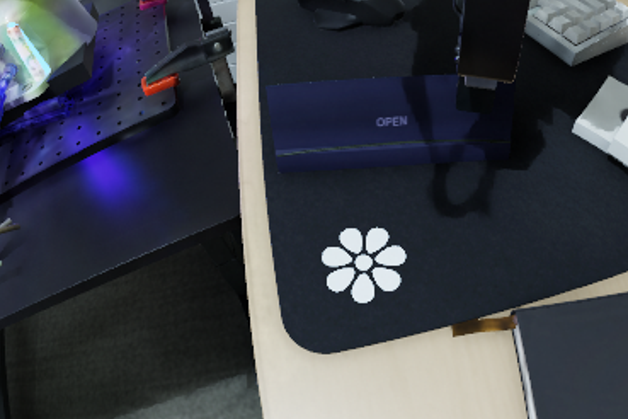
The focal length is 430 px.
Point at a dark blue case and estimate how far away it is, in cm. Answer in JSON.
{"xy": [385, 120], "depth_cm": 28.2}
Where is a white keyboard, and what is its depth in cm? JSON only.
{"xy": [577, 9], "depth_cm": 36.4}
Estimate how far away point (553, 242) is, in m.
0.266
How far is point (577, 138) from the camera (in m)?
0.313
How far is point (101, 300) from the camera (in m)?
1.060
